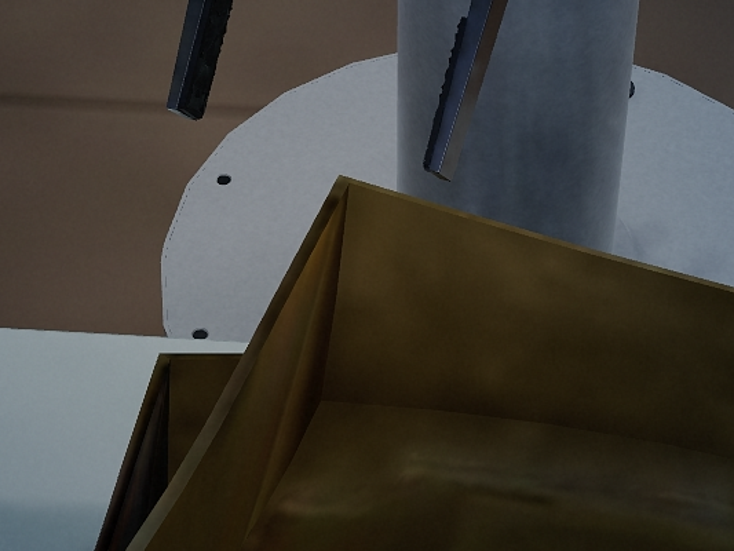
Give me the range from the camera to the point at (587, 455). approx. 82.5 centimeters
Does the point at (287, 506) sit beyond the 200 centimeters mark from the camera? no
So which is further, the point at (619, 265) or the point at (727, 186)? the point at (727, 186)
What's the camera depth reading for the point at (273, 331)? approx. 77.3 centimeters
